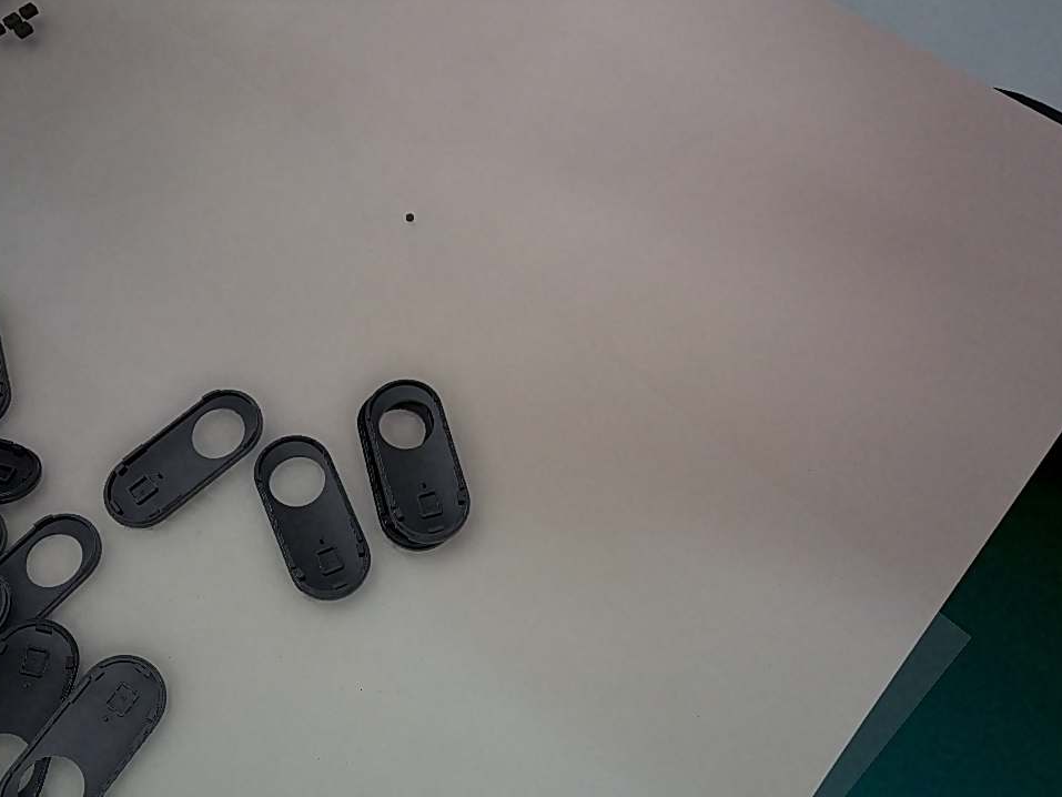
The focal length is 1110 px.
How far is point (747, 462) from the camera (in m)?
0.203
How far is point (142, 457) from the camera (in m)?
0.203
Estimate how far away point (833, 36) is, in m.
0.255
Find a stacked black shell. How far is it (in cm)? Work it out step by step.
Location: (434, 495)
Edge pixels: (378, 473), (455, 450)
Size in the image = sqrt((455 - 378)^2 + (473 - 450)^2) = 80 px
Real size ≈ 1.4 cm
Distance = focal length * real size / size in the image = 1110 * 1.4 / 80 = 19.4 cm
